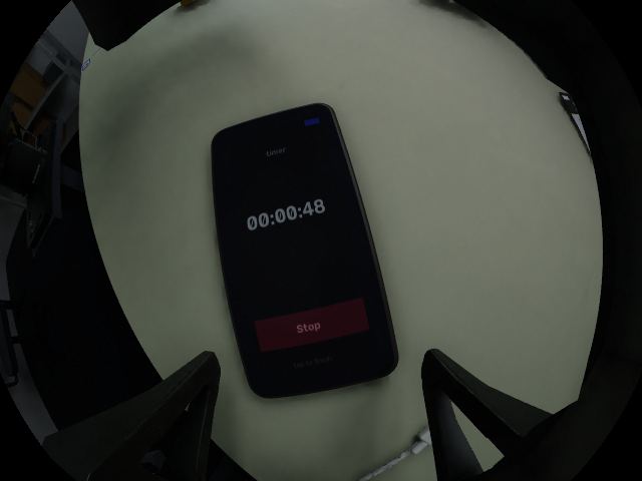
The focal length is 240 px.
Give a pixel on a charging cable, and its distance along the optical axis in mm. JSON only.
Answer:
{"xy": [372, 474], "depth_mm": 102}

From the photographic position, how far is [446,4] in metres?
0.178

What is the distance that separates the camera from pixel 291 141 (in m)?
0.133

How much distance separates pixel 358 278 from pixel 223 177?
9.7 centimetres

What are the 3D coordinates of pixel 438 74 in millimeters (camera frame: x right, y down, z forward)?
(100, -141, 152)

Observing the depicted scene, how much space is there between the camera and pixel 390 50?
0.518 ft

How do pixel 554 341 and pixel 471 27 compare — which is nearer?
pixel 554 341

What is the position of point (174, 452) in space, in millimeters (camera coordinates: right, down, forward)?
(-58, 83, 54)

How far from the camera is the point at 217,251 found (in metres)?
0.135

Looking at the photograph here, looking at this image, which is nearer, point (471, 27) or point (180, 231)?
point (180, 231)

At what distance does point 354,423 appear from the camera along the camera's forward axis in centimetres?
11.5

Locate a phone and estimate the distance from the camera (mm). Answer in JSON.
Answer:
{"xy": [280, 175], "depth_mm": 130}

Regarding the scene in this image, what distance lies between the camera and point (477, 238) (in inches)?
5.11

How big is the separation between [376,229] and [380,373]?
0.262ft

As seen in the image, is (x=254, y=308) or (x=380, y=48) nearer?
(x=254, y=308)

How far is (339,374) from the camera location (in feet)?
0.367

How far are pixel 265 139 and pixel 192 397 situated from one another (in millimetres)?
137

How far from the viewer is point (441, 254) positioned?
13.0 cm

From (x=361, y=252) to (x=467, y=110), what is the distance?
14.7 cm
